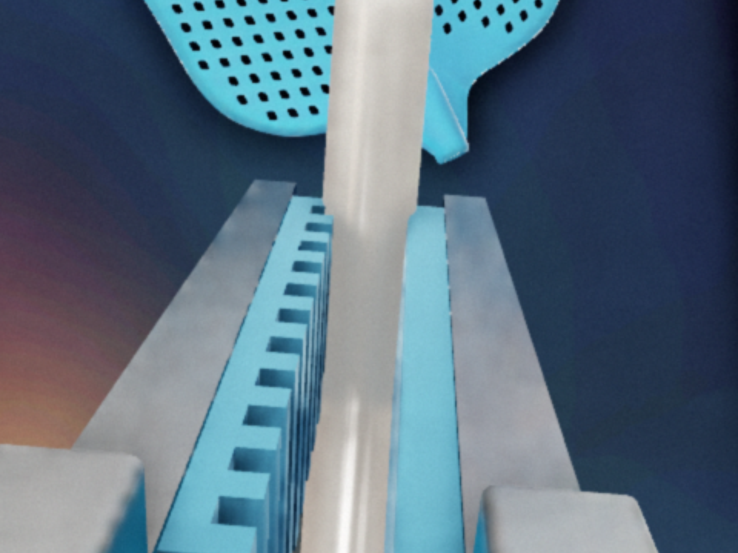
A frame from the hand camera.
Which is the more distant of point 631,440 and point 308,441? It would be point 631,440.
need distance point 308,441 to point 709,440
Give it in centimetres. About 17.9 centimetres, straight-line.
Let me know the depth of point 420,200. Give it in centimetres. Roughly 21.9 centimetres.
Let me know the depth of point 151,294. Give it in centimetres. That's 20.9 centimetres.
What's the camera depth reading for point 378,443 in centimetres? 8.2 centimetres or so.
